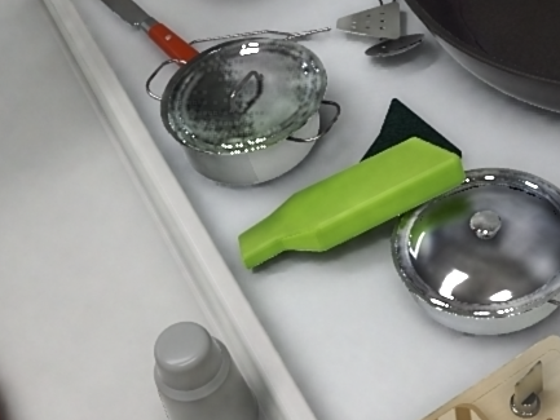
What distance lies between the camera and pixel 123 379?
2.033 feet

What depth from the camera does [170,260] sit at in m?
0.668

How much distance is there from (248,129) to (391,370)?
0.169m

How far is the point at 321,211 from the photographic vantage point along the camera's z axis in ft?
2.092

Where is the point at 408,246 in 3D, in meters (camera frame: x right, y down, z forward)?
(0.068, 0.020, 0.614)

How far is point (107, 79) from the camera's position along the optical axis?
29.31 inches

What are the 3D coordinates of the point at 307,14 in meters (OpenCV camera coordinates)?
(0.018, -0.133, 0.794)

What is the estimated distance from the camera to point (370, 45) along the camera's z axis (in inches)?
29.97

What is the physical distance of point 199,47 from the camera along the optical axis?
2.605 ft

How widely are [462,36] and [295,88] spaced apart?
12.7cm

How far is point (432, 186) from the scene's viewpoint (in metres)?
0.618

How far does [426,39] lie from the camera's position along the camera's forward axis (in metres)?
0.755
